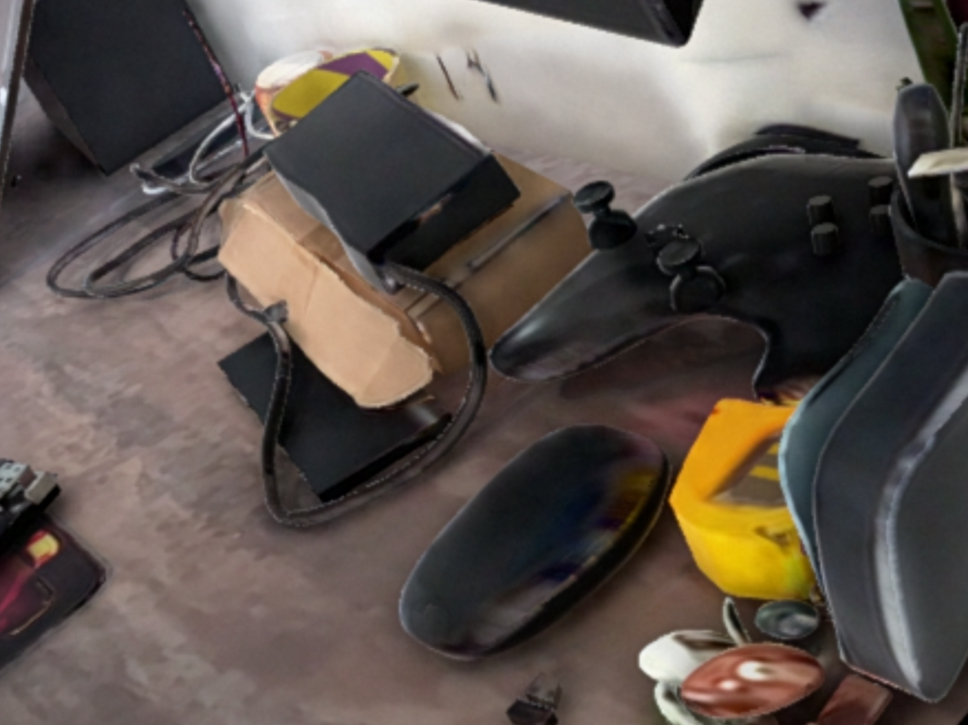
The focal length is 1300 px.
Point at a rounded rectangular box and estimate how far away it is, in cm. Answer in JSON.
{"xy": [891, 472], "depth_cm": 31.6}
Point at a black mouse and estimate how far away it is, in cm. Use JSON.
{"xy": [576, 518], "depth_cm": 44.9}
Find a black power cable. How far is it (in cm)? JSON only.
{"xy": [276, 314], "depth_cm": 64.6}
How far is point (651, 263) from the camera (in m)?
0.496
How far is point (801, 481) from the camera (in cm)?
34.2
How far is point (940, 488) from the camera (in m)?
0.328
